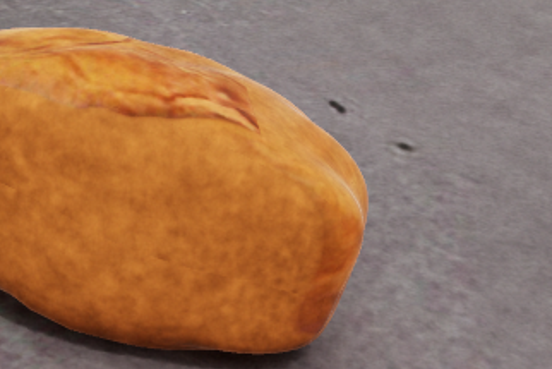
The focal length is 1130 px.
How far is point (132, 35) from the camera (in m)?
0.355
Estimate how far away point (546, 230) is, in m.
0.271
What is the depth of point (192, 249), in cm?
19.7
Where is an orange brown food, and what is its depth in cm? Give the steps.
Pixel: (45, 133)
Opposite edges: (91, 334), (163, 46)
Span in pixels = √((163 - 91)² + (334 - 46)²) = 297 px
Real span ≈ 5.6 cm
Depth = focal length × real span / span in pixels = 1130 × 5.6 / 297 = 21.3 cm
